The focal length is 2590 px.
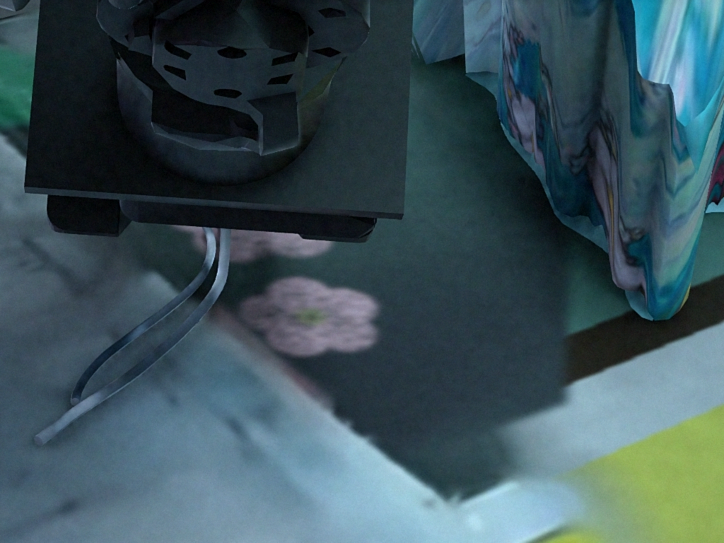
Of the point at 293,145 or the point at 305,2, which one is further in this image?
the point at 293,145

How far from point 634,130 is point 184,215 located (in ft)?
0.462

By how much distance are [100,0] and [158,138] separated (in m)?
0.106

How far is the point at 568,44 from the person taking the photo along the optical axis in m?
0.801

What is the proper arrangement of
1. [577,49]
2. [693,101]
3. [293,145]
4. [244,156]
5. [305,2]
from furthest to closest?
[577,49] > [693,101] > [244,156] > [293,145] > [305,2]

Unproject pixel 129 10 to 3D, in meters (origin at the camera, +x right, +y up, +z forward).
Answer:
(-0.052, 0.058, 0.575)

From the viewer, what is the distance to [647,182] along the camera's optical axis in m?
0.773

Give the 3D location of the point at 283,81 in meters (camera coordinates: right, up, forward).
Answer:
(-0.018, 0.043, 0.589)

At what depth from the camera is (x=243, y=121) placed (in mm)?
624

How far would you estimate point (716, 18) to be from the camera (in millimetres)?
756

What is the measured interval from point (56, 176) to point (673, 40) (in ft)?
0.616

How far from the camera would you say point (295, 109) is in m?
0.600

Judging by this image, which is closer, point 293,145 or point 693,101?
point 293,145

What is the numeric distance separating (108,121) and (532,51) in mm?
199

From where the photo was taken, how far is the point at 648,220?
785mm

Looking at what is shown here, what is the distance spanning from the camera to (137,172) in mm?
695

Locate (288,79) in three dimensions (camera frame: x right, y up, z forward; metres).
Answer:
(-0.017, 0.044, 0.589)

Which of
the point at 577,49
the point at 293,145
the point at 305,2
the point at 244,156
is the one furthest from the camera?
the point at 577,49

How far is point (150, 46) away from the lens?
1.957 feet

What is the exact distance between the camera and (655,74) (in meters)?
0.753

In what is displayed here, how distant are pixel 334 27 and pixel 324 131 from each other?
12.5cm

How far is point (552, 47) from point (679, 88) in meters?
0.091
